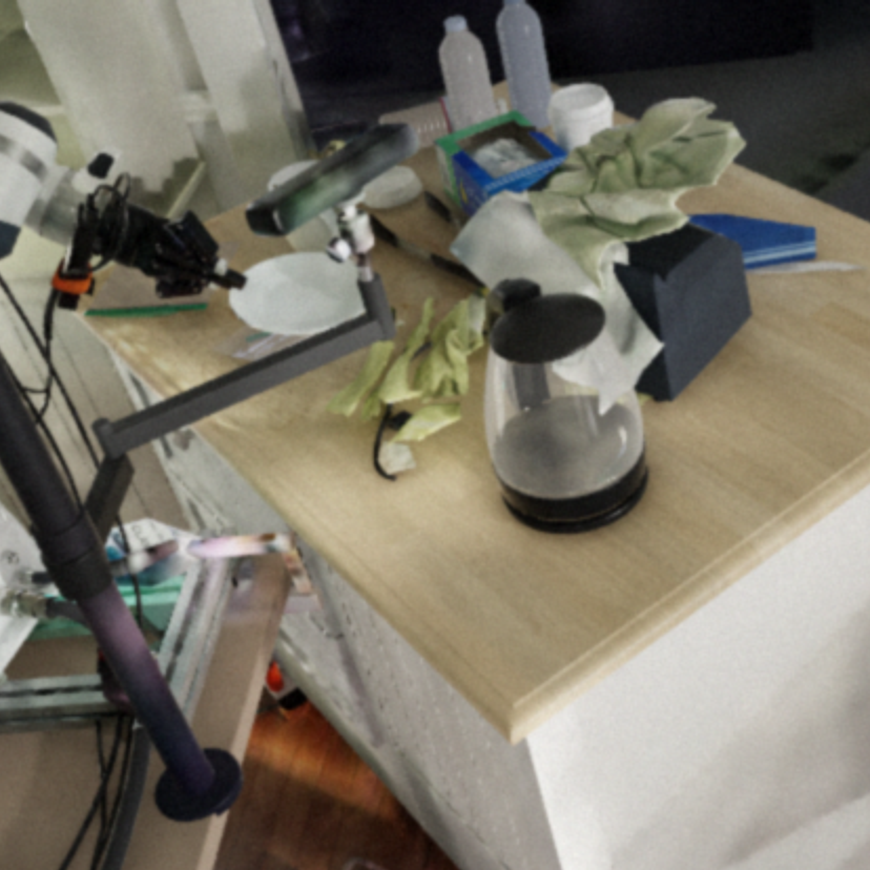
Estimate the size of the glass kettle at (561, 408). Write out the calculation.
Real span: about 22.1 cm
Opposite edges: (545, 294), (577, 520)
Span in pixels = sqrt((577 - 545)^2 + (520 - 294)^2) = 228 px
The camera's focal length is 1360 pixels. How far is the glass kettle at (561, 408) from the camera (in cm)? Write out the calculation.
Depth = focal length * real span / span in pixels = 1360 * 22.1 / 228 = 131.8 cm
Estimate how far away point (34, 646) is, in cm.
142.2
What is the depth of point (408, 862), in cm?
213.6
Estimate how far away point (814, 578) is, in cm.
145.9
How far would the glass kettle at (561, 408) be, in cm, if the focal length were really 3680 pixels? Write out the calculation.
Depth = focal length * real span / span in pixels = 3680 * 22.1 / 228 = 356.7 cm
